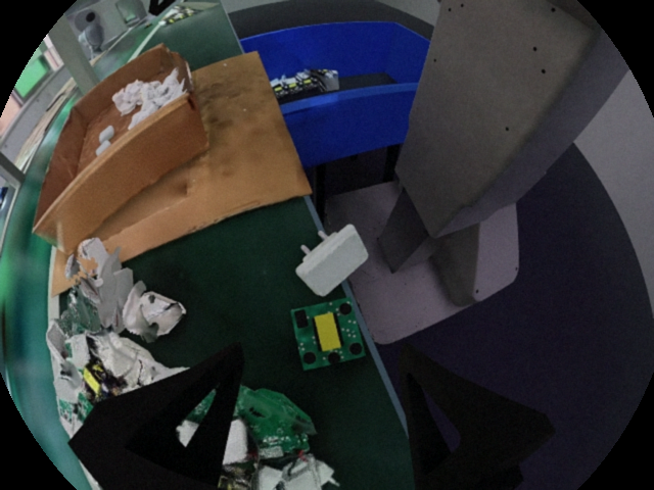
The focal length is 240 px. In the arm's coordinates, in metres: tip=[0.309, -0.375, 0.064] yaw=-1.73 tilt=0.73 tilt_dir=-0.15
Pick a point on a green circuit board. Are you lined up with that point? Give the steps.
Green circuit board: pixel (338, 328)
Where the gripper would land if lowered straight down: (322, 350)
Gap right in the image ≈ 0.011 m
Gap up in the image ≈ 0.015 m
Image right, in the arm's axes = (cos(yaw), sin(yaw)) = (cos(-1.73), sin(-1.73)) = (-0.159, -0.987)
Image up, in the arm's axes = (-sin(yaw), cos(yaw)) = (0.987, -0.159)
Move = gap right × image right + gap up × image up = 0.011 × (-0.159, -0.987) + 0.015 × (0.987, -0.159) = (0.013, -0.013) m
Target = tip + move = (0.309, -0.375) + (0.013, -0.013) = (0.322, -0.388) m
Length of the move = √(0.013² + (-0.013)²) = 0.018 m
Lined up (within 0.02 m)? 0.018 < 0.02, so yes
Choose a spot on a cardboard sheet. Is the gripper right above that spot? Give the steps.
Cardboard sheet: pixel (189, 199)
Where the gripper would land if lowered straight down: (322, 350)
Gap right in the image ≈ -0.138 m
Gap up in the image ≈ 0.126 m
Image right, in the arm's axes = (cos(yaw), sin(yaw)) = (cos(-1.73), sin(-1.73)) = (-0.159, -0.987)
Image up, in the arm's axes = (-sin(yaw), cos(yaw)) = (0.987, -0.159)
Move = gap right × image right + gap up × image up = -0.138 × (-0.159, -0.987) + 0.126 × (0.987, -0.159) = (0.146, 0.116) m
Target = tip + move = (0.309, -0.375) + (0.146, 0.116) = (0.455, -0.259) m
Length of the move = √(0.146² + 0.116²) = 0.186 m
Lined up (within 0.02 m)? 0.186 ≥ 0.02, so no
